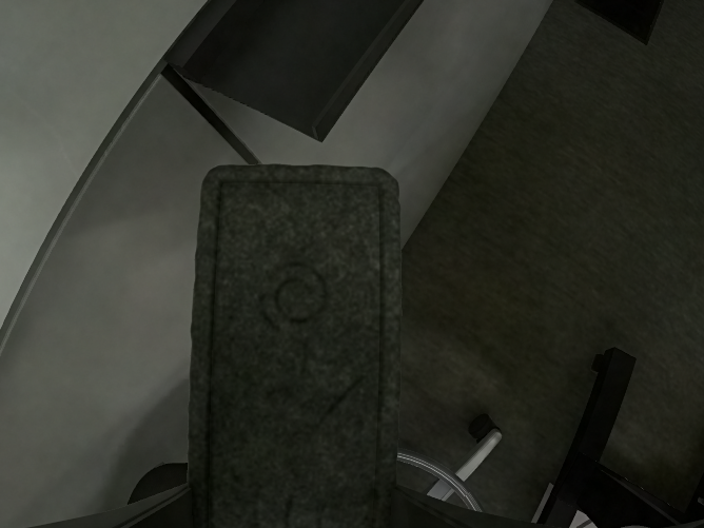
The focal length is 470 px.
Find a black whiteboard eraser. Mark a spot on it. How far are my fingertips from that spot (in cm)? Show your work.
Where the fingertips would meet: pixel (286, 498), depth ≈ 10.9 cm
Black whiteboard eraser: pixel (311, 316), depth ≈ 10.6 cm
Forward = object depth - fingertip depth = 10.6 - 10.9 = -0.3 cm
Right of the fingertips ≈ 0.6 cm
Down from the fingertips ≈ -4.6 cm
Distance = √(forward² + right² + down²) = √((-0.3)² + 0.6² + (-4.6)²) = 4.6 cm
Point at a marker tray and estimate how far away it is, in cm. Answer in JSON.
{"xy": [319, 37], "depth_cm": 17.9}
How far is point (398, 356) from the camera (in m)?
0.10
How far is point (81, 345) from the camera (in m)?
0.25
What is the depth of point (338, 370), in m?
0.10
